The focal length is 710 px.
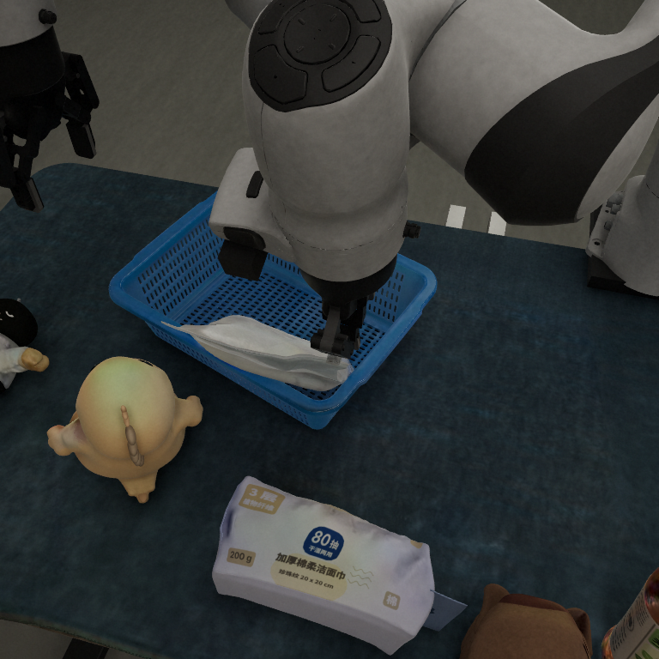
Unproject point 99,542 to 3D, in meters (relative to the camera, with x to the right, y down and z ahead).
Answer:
(-0.253, 0.234, 0.774)

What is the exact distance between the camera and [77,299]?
1010 mm

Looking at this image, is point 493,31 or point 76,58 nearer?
point 493,31

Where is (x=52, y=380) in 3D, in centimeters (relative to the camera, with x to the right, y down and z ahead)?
(-35.9, 6.6, 91.7)

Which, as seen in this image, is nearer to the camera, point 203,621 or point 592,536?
point 203,621

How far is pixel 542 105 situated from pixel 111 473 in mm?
598

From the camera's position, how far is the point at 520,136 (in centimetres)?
34.6

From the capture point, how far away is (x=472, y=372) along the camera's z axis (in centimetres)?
92.5

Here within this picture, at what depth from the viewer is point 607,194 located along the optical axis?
0.370 m

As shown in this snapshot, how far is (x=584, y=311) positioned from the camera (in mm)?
995

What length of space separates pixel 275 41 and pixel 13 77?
0.356 m

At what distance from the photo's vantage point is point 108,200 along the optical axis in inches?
45.38

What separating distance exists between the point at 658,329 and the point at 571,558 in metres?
0.378

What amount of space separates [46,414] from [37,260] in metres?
0.290

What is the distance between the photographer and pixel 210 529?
0.784m

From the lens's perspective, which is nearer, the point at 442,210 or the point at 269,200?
the point at 269,200

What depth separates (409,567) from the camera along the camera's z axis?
642mm
